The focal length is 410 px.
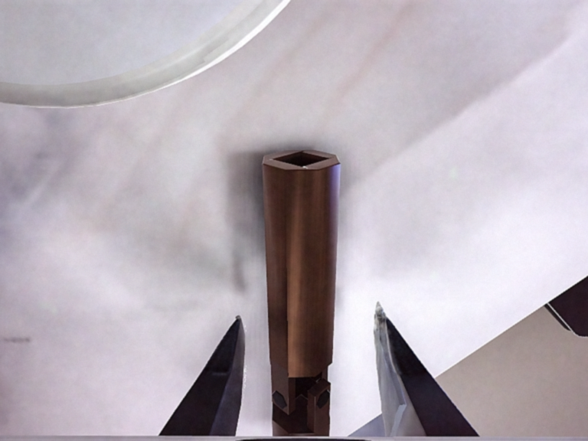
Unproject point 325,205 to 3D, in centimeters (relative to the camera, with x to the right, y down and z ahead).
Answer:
(0.8, -0.4, 10.4)

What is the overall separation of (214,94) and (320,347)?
0.08m

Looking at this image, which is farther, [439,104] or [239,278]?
[239,278]

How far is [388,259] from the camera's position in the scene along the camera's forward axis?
13.2 cm

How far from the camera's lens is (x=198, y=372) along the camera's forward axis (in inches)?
5.89

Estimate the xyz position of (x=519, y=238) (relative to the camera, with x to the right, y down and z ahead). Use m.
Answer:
(0.072, 0.006, 0.130)

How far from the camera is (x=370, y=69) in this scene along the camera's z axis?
109 mm

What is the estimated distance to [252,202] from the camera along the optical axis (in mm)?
124

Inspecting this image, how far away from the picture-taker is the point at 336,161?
0.10 m

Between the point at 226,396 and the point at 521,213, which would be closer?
the point at 226,396

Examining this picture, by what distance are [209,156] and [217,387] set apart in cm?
6.2

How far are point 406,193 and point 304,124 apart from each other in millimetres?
38

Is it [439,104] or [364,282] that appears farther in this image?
[364,282]

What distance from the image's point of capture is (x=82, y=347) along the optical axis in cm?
14.4

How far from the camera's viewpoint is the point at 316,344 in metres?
0.12

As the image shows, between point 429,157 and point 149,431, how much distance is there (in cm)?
14.6

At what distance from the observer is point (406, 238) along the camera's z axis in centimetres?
13.0
